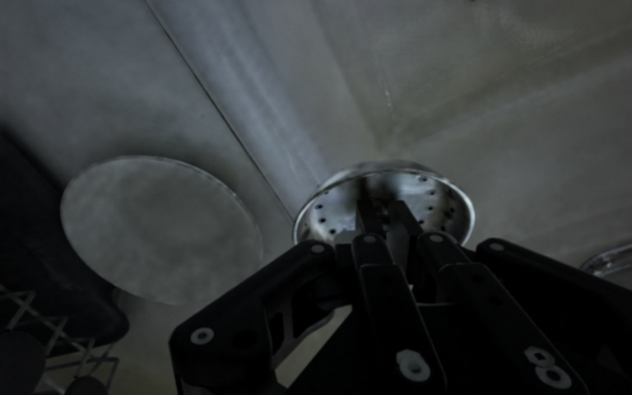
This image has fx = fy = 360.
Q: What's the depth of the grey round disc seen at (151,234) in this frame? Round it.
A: About 0.29 m.
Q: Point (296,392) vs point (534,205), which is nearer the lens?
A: Point (296,392).
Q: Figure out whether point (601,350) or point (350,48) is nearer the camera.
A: Point (601,350).
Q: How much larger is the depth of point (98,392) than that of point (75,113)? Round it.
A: About 0.04 m.
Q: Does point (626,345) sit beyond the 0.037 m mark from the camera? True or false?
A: True.
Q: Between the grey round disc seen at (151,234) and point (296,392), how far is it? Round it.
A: About 0.25 m.
